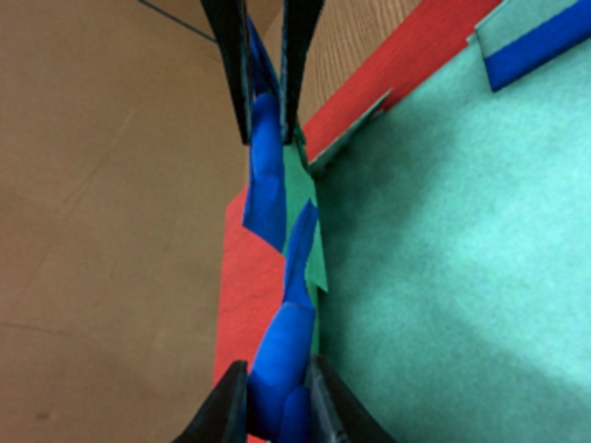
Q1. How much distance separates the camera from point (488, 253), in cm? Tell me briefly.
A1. The camera is 16.1 cm from point (488, 253).

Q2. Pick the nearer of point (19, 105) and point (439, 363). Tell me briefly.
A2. Point (439, 363) is nearer.

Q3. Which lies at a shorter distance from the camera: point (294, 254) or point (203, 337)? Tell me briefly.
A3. Point (294, 254) is the nearer one.

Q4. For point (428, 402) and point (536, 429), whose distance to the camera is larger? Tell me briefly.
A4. That would be point (428, 402).

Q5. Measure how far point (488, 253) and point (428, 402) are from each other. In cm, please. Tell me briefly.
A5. I get 7.4 cm.

